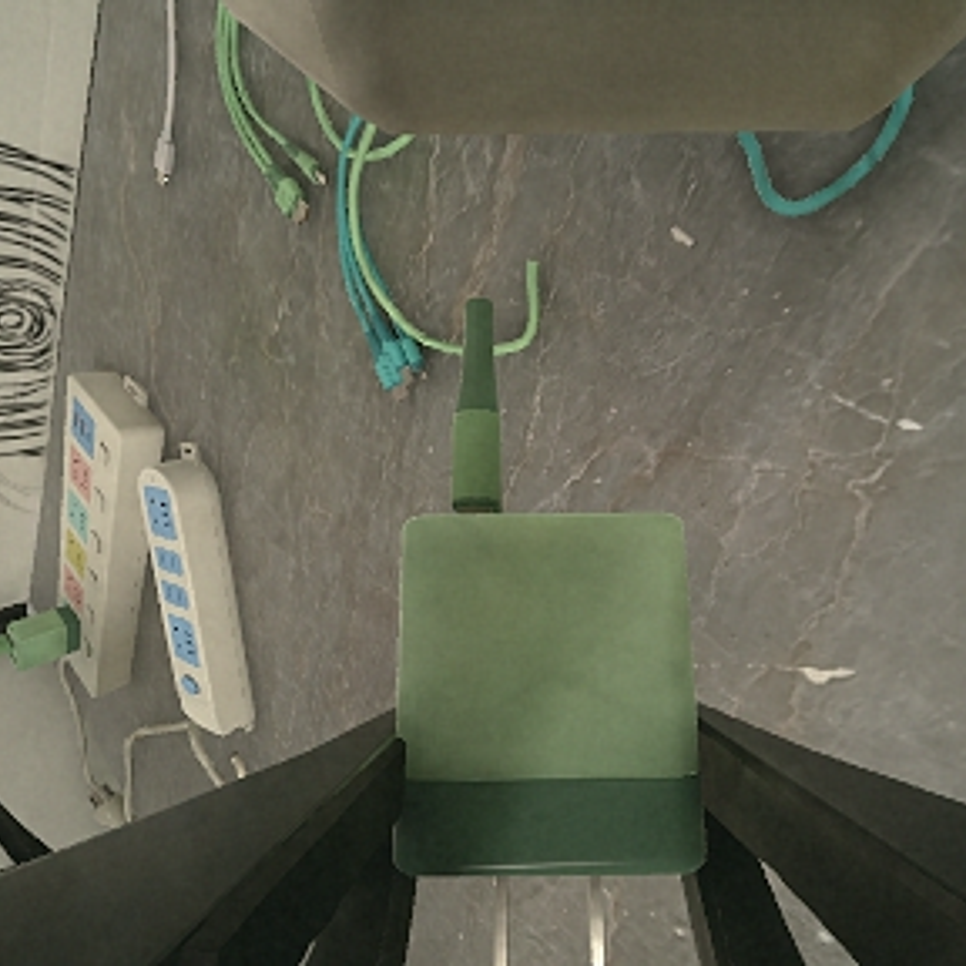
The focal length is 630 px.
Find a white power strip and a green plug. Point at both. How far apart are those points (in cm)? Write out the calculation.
White power strip: pixel (92, 508), depth: about 46.5 cm
Green plug: pixel (575, 632), depth: about 8.1 cm
Difference in the image plane: about 32.5 cm
Depth difference = 46.5 - 8.1 = 38.4 cm
Straight-line distance = sqrt(difference in the image plane^2 + depth difference^2) = sqrt(32.5^2 + 38.4^2) = 50.3 cm
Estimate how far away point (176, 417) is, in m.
0.424
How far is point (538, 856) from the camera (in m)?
0.075
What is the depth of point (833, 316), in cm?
18.3
